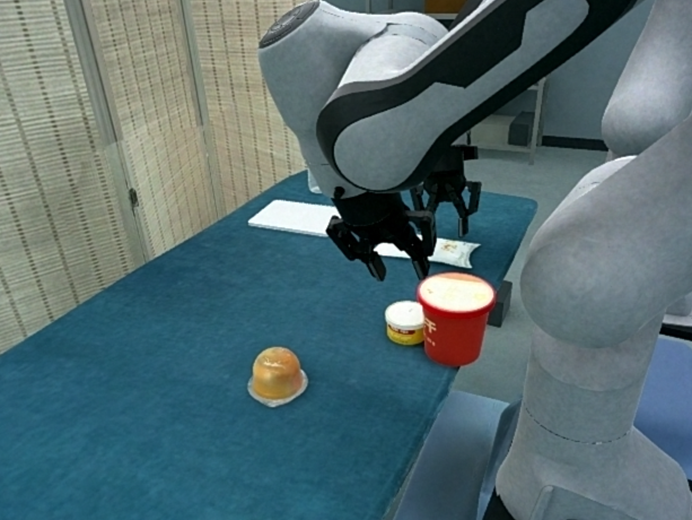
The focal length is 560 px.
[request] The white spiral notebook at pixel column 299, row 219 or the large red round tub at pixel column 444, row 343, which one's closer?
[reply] The large red round tub.
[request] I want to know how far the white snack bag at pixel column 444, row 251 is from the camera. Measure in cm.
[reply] Roughly 119 cm.
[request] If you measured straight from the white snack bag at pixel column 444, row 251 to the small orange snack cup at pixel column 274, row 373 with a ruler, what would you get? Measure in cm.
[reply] Roughly 52 cm.
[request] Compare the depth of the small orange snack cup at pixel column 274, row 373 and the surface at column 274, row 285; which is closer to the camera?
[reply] The small orange snack cup at pixel column 274, row 373.
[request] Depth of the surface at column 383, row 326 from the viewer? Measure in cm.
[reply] Roughly 99 cm.
